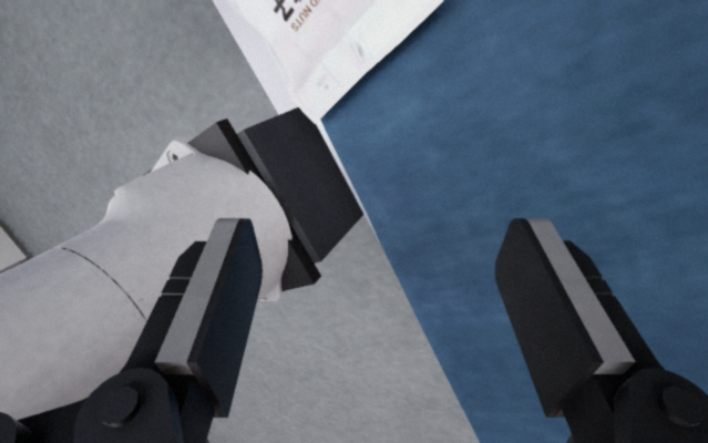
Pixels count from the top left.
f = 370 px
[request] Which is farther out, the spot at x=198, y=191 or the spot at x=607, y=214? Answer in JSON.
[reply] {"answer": "spot at x=198, y=191"}
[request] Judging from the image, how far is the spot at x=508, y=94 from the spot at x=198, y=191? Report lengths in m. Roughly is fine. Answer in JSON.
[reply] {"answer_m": 0.24}
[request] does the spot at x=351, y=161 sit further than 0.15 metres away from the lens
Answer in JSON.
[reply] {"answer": true}
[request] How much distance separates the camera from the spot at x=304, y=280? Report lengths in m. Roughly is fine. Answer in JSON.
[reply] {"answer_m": 0.36}
